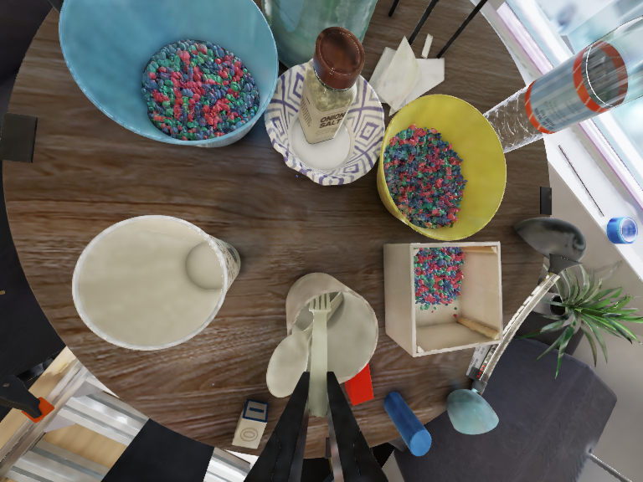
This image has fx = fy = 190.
checking depth order, the potted plant at (590, 293) or the ladle at (545, 236) nearer the camera?
[A] the ladle
[B] the potted plant
Answer: [A] the ladle
Range to the paper cup at (144, 305)?
[A] 9 centimeters
[B] 16 centimeters
Answer: [B] 16 centimeters
Between the yellow bowl at (439, 201) and the cream fork at (320, 339), which is nearer the lens?
[A] the yellow bowl
[B] the cream fork
Answer: [B] the cream fork
Determine whether the light brown box at (467, 306) is positioned at a distance of less than 60 centimeters from the camera.
[A] Yes
[B] No
Answer: [A] Yes
